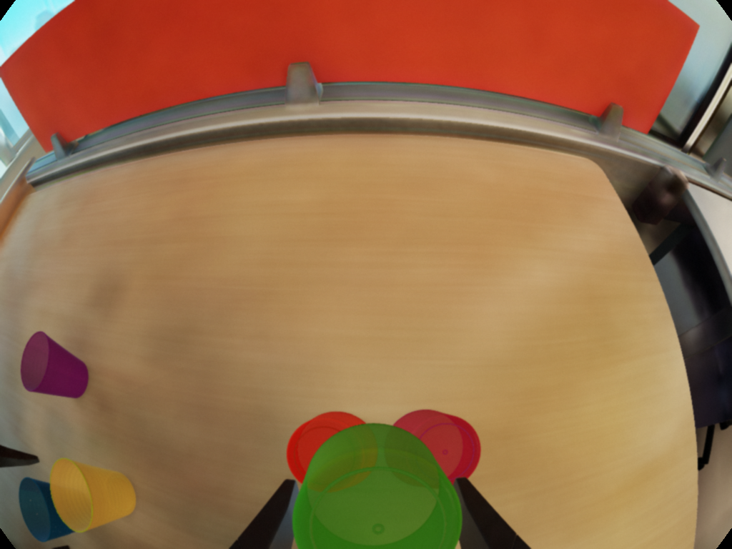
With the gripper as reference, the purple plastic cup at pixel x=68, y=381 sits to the left.
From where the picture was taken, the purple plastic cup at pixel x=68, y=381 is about 23 cm away.
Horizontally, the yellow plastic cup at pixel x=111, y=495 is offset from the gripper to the left.
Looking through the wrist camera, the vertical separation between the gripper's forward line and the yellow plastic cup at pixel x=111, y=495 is 15 cm down.
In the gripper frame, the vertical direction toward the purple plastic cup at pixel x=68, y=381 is down.
